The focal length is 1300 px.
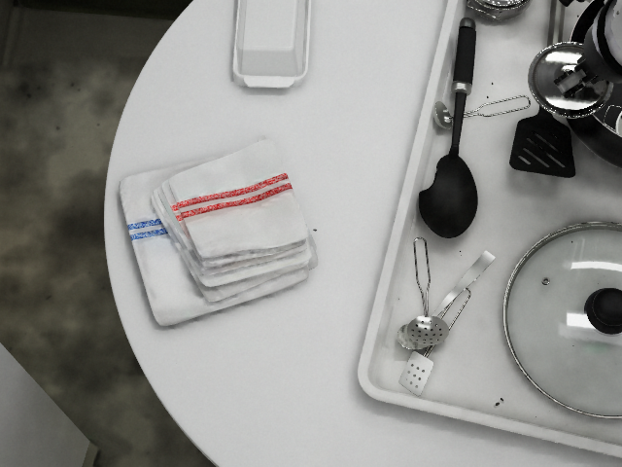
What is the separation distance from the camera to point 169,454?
2.257 meters

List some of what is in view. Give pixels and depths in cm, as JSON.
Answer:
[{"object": "wire handled utensil", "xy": [418, 338], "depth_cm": 156.2}, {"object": "black slotted utensil", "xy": [537, 123], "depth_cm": 167.1}, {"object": "folded towel", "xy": [224, 243], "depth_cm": 156.3}, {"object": "black handled utensil", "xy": [446, 204], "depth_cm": 163.5}, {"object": "small metal utensil", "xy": [439, 113], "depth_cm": 167.8}]

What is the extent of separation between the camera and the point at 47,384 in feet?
7.577

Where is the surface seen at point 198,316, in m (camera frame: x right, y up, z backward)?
(-0.138, -0.102, -1.599)

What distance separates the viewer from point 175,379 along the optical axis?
1571mm

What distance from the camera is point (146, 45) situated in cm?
254.7

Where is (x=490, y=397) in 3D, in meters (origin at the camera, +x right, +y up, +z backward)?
(0.212, -0.194, -1.546)

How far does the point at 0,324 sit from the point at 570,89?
50.79 inches

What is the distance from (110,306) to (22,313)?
16.0 centimetres

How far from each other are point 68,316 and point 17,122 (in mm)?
411

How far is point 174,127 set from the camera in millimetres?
1693

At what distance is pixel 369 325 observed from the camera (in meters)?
1.559

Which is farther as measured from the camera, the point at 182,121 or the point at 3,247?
the point at 3,247

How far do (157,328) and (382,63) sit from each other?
458 mm

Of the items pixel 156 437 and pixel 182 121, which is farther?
pixel 156 437

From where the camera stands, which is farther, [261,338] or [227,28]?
[227,28]

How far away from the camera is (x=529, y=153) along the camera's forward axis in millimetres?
1661

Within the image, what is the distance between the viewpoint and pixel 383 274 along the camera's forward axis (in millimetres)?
1583
